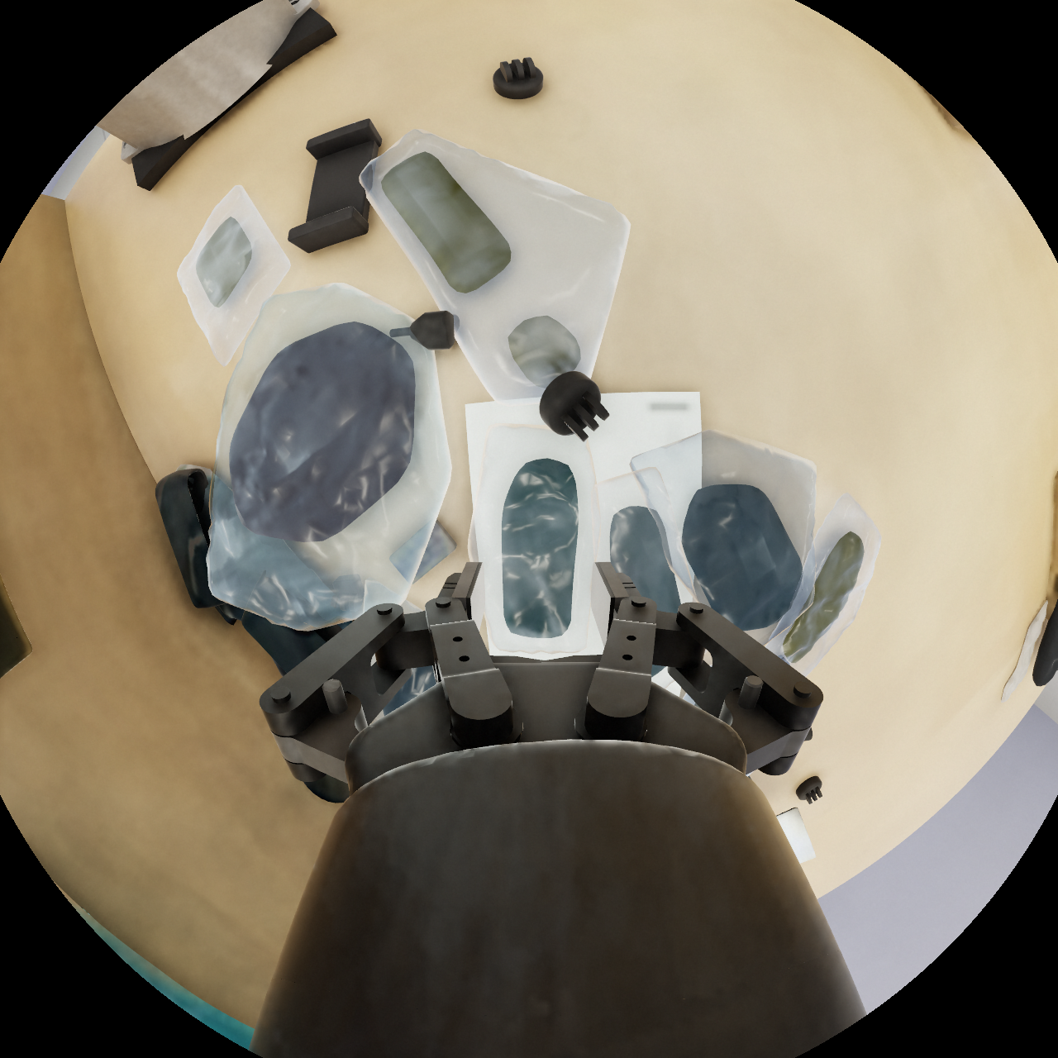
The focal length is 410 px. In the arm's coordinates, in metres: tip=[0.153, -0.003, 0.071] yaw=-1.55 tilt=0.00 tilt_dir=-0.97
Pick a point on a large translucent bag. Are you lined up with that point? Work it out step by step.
Large translucent bag: pixel (331, 421)
Spot straight below the gripper: (538, 582)
Offset right in the image ≈ -0.089 m
Offset up in the image ≈ 0.071 m
Image right, in the arm's axes = (cos(yaw), sin(yaw)) = (cos(-1.55), sin(-1.55)) = (0.021, -1.000)
Image up, in the arm's axes = (-sin(yaw), cos(yaw)) = (1.000, 0.021)
Move = offset right * image right + offset up * image up = -0.089 * (0.021, -1.000) + 0.071 * (1.000, 0.021) = (0.069, 0.090) m
Goal = tip + move = (0.153, -0.003) + (0.069, 0.090) = (0.222, 0.087) m
Distance to move = sqrt(0.069^2 + 0.090^2) = 0.113 m
Lined up (within 0.02 m)? 0.113 >= 0.02, so no
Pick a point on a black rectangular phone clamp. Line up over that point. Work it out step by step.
Black rectangular phone clamp: pixel (358, 147)
Spot straight below the gripper: (538, 582)
Offset right in the image ≈ -0.090 m
Offset up in the image ≈ 0.222 m
Image right, in the arm's axes = (cos(yaw), sin(yaw)) = (cos(-1.55), sin(-1.55)) = (0.021, -1.000)
Image up, in the arm's axes = (-sin(yaw), cos(yaw)) = (1.000, 0.021)
Move = offset right * image right + offset up * image up = -0.090 * (0.021, -1.000) + 0.222 * (1.000, 0.021) = (0.220, 0.095) m
Goal = tip + move = (0.153, -0.003) + (0.220, 0.095) = (0.373, 0.092) m
Distance to move = sqrt(0.220^2 + 0.095^2) = 0.240 m
Lined up before the move (within 0.02 m)? 0.240 >= 0.02, so no
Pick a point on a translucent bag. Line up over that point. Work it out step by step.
Translucent bag: pixel (715, 516)
Spot straight below the gripper: (538, 582)
Offset right in the image ≈ 0.084 m
Offset up in the image ≈ 0.026 m
Image right, in the arm's axes = (cos(yaw), sin(yaw)) = (cos(-1.55), sin(-1.55)) = (0.021, -1.000)
Image up, in the arm's axes = (-sin(yaw), cos(yaw)) = (1.000, 0.021)
Move = offset right * image right + offset up * image up = 0.084 * (0.021, -1.000) + 0.026 * (1.000, 0.021) = (0.028, -0.083) m
Goal = tip + move = (0.153, -0.003) + (0.028, -0.083) = (0.181, -0.086) m
Distance to move = sqrt(0.028^2 + (-0.083)^2) = 0.088 m
Lined up before the move (within 0.02 m)? 0.088 >= 0.02, so no
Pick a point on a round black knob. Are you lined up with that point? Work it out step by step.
Round black knob: pixel (531, 83)
Spot straight below the gripper: (538, 582)
Offset right in the image ≈ -0.002 m
Offset up in the image ≈ 0.257 m
Image right, in the arm's axes = (cos(yaw), sin(yaw)) = (cos(-1.55), sin(-1.55)) = (0.021, -1.000)
Image up, in the arm's axes = (-sin(yaw), cos(yaw)) = (1.000, 0.021)
Move = offset right * image right + offset up * image up = -0.002 * (0.021, -1.000) + 0.257 * (1.000, 0.021) = (0.257, 0.007) m
Goal = tip + move = (0.153, -0.003) + (0.257, 0.007) = (0.410, 0.004) m
Distance to move = sqrt(0.257^2 + 0.007^2) = 0.257 m
Lined up (within 0.02 m)? 0.257 >= 0.02, so no
